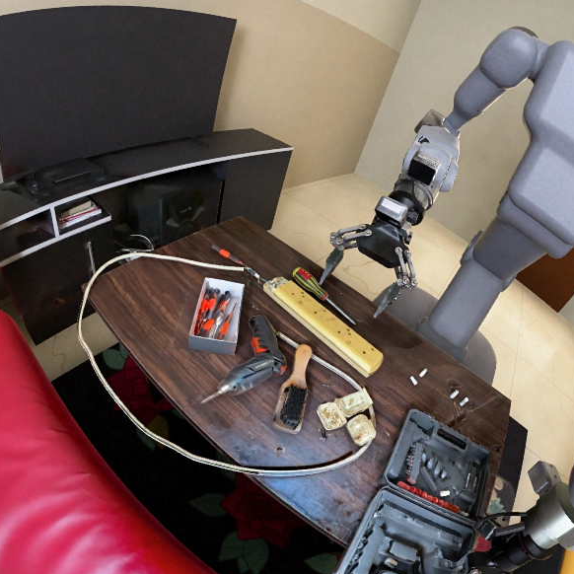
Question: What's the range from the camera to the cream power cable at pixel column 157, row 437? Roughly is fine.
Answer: 43 cm.

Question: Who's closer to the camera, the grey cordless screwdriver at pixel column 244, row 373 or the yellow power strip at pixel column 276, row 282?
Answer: The grey cordless screwdriver.

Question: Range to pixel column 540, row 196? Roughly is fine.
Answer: 46 cm.

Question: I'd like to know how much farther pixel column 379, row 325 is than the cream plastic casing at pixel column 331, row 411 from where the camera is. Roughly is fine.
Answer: 19 cm.

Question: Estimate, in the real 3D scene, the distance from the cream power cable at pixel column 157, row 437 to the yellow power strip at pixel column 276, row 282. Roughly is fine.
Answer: 43 cm.

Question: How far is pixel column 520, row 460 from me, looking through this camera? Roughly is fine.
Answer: 96 cm.

